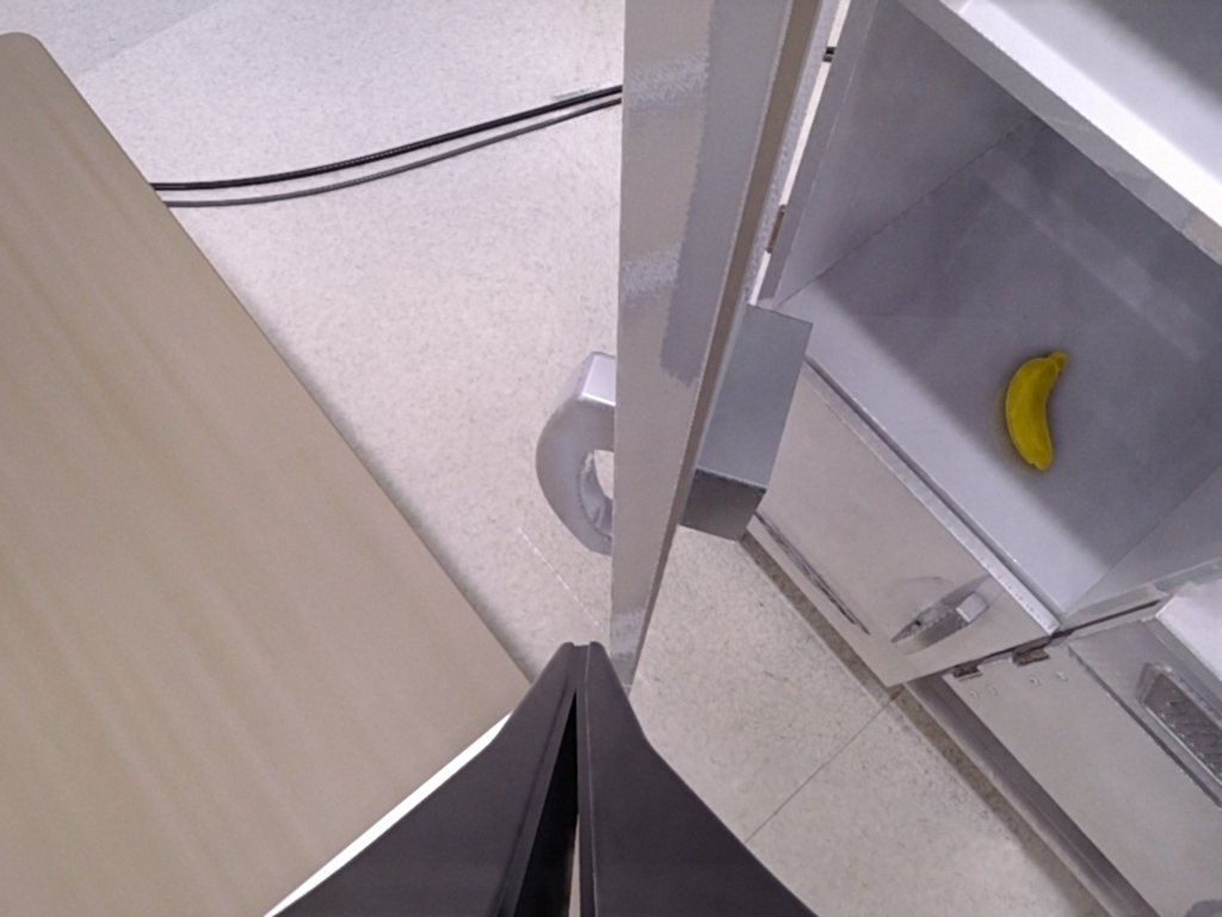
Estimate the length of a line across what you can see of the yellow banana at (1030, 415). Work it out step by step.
Actual span ~ 5.8 cm
Endpoints: (1024, 458), (1040, 358)
Apparent span = sqrt((1040 - 1024)**2 + (458 - 358)**2) = 101 px
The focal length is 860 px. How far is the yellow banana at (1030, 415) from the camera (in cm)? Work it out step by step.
Distance = focal length * actual span / apparent span = 860 * 5.8 / 101 = 49.4 cm
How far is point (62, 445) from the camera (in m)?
0.52
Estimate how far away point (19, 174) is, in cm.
58.2
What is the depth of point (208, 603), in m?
0.48
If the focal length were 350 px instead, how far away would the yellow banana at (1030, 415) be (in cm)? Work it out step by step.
Distance = focal length * actual span / apparent span = 350 * 5.8 / 101 = 20.1 cm
